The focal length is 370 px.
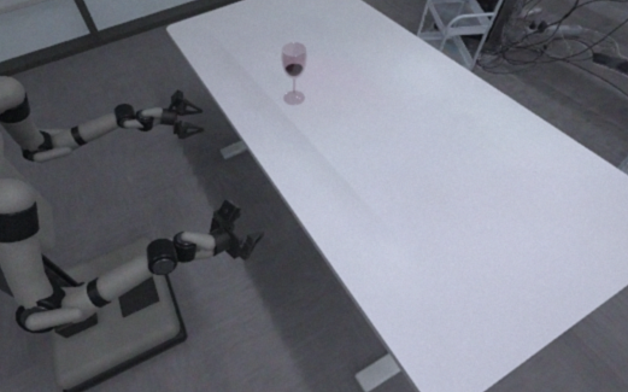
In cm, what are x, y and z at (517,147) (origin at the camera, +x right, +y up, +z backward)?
(57.5, 14.5, -116.2)

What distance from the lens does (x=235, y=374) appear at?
1.49 meters

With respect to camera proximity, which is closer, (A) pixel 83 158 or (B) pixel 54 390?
(B) pixel 54 390

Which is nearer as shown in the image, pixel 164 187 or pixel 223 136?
pixel 164 187

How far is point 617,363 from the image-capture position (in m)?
1.61

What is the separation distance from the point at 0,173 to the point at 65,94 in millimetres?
2094

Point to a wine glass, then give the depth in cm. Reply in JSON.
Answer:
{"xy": [291, 59], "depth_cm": 109.4}

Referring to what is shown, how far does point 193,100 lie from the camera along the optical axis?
7.804ft

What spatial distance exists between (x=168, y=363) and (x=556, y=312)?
52.28 inches

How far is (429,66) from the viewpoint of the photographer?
137.2 centimetres

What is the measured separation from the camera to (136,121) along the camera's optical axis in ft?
3.68

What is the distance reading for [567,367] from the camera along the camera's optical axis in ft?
5.22

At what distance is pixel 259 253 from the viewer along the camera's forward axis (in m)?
1.78

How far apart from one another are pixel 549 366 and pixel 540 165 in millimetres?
891

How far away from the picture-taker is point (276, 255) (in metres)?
1.78

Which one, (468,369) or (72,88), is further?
(72,88)

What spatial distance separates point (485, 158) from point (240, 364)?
45.90 inches

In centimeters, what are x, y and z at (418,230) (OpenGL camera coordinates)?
(25.4, -8.4, -99.2)
